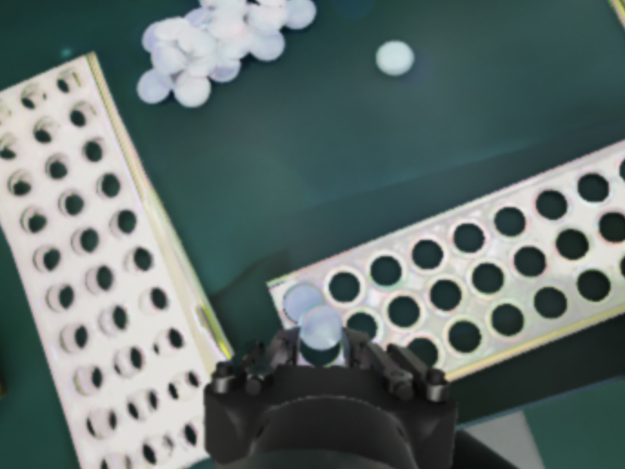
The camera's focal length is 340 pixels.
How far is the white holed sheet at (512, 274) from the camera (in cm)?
26.0
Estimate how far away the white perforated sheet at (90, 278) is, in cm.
28.2
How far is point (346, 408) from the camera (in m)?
0.09
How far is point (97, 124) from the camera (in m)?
0.29
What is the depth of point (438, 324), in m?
0.26
